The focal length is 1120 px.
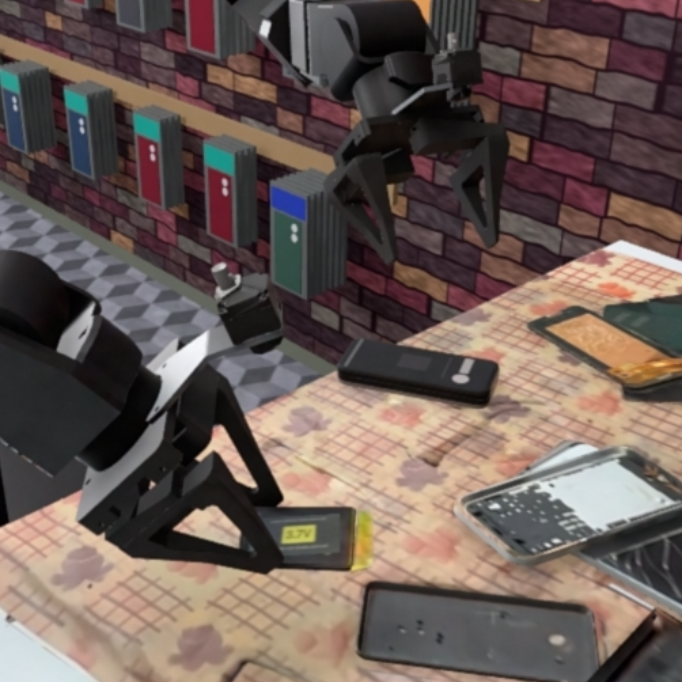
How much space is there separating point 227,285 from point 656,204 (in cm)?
126.8

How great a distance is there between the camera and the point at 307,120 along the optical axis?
7.098 feet

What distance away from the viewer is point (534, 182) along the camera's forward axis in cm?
181.8

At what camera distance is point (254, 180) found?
2.295 meters

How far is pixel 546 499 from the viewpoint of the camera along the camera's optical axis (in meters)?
0.744

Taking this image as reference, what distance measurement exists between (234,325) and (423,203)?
5.005ft

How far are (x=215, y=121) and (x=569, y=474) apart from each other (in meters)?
1.736

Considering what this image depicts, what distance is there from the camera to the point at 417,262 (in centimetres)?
207.0

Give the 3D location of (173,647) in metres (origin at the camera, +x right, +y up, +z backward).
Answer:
(-0.096, -0.175, -0.630)

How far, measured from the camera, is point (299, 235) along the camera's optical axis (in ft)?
6.830

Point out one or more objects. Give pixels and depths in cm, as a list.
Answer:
- grey phone back cover [442,625]: 65.4 cm

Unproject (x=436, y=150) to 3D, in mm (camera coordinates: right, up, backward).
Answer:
(70, 142, -853)

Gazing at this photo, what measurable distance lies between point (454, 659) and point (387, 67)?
0.440 meters

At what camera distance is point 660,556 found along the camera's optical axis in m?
0.706

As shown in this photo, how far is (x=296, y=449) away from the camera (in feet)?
2.649
